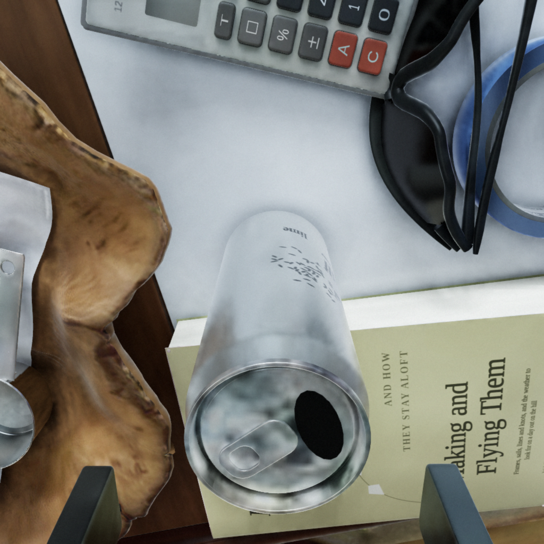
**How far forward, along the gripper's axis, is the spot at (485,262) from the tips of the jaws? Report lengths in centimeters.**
16.1

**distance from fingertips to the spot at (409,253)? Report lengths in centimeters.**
17.8

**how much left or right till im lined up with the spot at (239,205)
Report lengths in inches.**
left: 0.7

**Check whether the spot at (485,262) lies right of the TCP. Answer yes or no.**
yes

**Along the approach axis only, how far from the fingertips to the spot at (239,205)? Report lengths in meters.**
0.161

